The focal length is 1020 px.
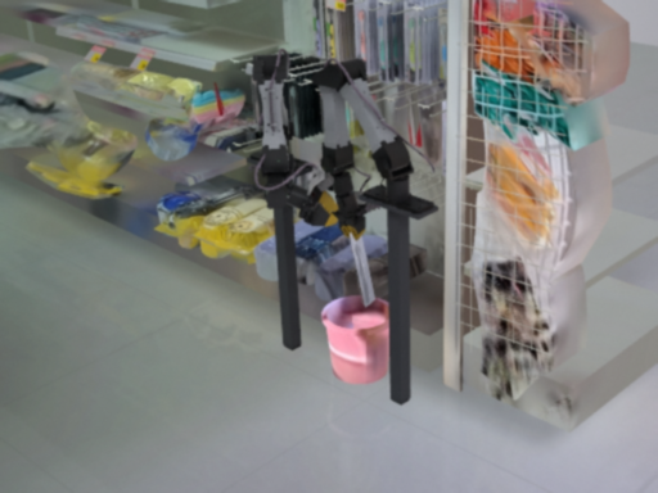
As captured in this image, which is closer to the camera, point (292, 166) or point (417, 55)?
point (292, 166)

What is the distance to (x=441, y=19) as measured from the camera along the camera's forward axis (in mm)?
2759

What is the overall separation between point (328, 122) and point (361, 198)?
23.4 centimetres

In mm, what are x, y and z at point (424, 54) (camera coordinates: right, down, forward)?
(271, -544, 2876)

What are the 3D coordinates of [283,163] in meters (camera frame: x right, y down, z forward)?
(-0.120, -0.217, 2.665)

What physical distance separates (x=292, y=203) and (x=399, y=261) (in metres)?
0.327

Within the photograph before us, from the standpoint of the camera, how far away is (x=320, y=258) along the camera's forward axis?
3.318 metres

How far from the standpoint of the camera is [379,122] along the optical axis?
8.690ft

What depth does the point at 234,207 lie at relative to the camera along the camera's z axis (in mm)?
3621

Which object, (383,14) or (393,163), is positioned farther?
(383,14)

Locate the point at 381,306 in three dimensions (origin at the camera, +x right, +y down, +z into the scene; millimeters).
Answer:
(159, 182, 3100)

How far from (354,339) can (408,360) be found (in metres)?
0.175

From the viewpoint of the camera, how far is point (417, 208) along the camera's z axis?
261.6cm

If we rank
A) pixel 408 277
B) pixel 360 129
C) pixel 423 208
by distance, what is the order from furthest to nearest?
1. pixel 360 129
2. pixel 408 277
3. pixel 423 208

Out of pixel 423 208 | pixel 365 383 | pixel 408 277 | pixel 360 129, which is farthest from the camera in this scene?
pixel 360 129

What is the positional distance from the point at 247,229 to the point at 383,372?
0.748 meters

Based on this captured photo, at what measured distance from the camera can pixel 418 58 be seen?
9.379 ft

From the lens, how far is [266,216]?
3565mm

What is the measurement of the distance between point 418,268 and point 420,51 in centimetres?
78.3

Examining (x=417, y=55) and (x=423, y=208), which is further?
(x=417, y=55)

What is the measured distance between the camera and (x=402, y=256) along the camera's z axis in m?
2.741

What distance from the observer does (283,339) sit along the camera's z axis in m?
3.250

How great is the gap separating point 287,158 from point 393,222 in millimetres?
330
